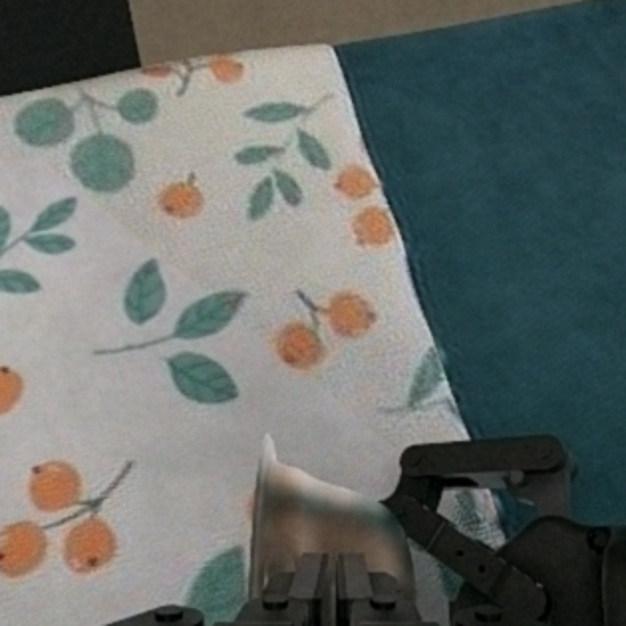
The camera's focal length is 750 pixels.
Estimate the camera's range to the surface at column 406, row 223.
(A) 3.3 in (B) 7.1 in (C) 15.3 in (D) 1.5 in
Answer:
C
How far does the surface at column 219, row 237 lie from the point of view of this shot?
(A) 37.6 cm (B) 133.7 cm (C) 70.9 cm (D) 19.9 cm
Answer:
A
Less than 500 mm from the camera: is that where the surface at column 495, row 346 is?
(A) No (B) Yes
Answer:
B
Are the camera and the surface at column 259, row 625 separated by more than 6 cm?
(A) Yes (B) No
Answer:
A
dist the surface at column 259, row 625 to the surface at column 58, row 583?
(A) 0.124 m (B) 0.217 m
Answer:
B
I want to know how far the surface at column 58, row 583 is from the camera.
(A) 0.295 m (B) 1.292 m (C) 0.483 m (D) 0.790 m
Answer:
A
